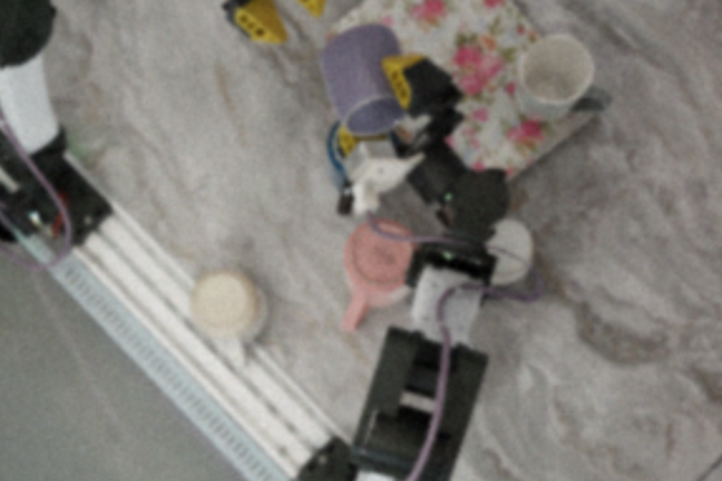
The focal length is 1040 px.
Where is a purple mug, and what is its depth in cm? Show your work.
Location: (373, 89)
Endpoints: (358, 25), (366, 135)
Span in pixels = √((366 - 358)² + (135 - 25)²) = 110 px
Actual span ≈ 11.3 cm
Distance from the camera = focal length × actual span / span in pixels = 1040 × 11.3 / 110 = 106.8 cm
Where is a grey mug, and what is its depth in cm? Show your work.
Location: (567, 69)
Endpoints: (515, 83), (593, 71)
Span in pixels = √((593 - 515)² + (83 - 71)²) = 79 px
Actual span ≈ 9.3 cm
Distance from the camera = focal length × actual span / span in pixels = 1040 × 9.3 / 79 = 122.4 cm
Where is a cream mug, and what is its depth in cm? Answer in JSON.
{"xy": [215, 300], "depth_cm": 123.7}
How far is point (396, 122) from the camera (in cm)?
112.0
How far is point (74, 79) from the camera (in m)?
1.38
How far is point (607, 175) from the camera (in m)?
1.28
